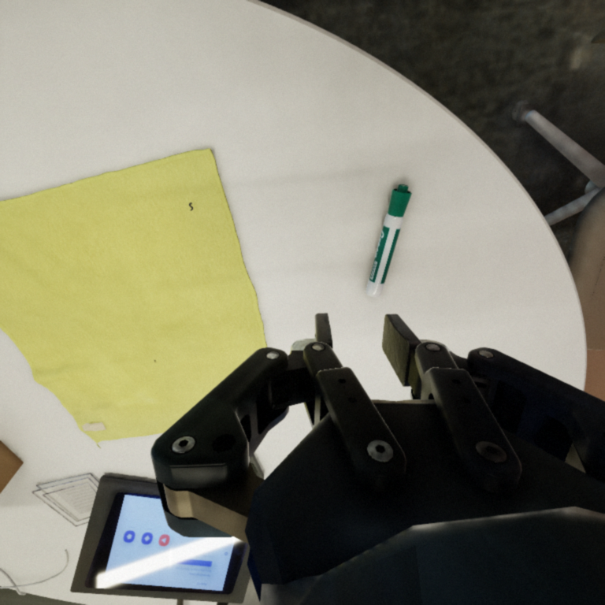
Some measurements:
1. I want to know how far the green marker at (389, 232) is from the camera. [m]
0.308 metres.
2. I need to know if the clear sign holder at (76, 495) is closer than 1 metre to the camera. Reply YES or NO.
YES.
